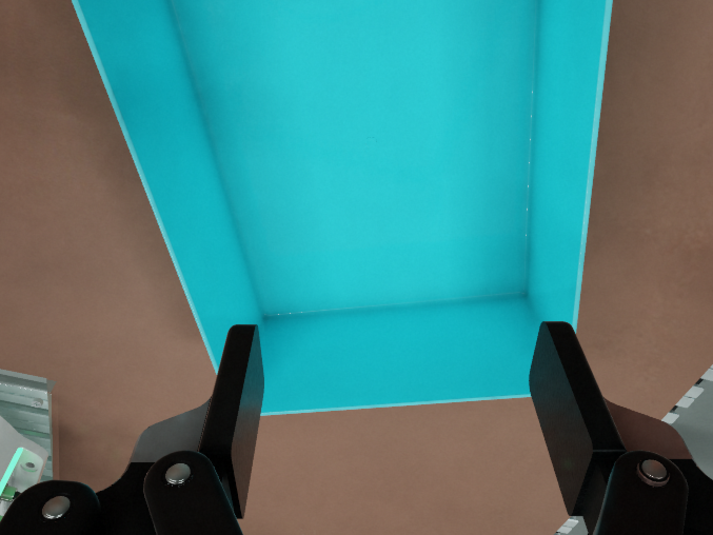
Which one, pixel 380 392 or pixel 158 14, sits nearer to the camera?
pixel 158 14

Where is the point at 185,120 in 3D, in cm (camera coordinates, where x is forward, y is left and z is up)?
(40.1, 10.9, 9.4)

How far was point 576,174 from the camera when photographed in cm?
35.6

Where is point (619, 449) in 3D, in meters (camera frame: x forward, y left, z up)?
(0.112, -0.047, -0.033)

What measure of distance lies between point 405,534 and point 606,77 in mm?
570

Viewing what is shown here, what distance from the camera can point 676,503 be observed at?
10.0cm

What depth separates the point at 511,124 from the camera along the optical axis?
430 mm

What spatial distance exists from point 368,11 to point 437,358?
0.826ft

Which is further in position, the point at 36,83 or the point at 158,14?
the point at 36,83

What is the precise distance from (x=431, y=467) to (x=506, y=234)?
0.305m

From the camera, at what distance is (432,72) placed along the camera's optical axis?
16.10 inches

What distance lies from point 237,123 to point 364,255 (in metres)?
0.142

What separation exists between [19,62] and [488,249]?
1.170 feet

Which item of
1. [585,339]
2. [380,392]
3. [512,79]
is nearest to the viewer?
[512,79]

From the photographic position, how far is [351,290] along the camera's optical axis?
52.0cm

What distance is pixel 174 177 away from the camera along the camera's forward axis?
1.249 feet

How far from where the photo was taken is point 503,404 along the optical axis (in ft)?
1.987

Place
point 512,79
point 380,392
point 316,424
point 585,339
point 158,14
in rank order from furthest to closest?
point 316,424 → point 585,339 → point 380,392 → point 512,79 → point 158,14

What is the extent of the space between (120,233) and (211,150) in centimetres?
11.5

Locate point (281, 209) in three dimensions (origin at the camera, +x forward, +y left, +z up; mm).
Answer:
(474, 57, 44)

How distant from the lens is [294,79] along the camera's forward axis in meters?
0.414

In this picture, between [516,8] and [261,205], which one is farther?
[261,205]

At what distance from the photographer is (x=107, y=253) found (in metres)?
0.507
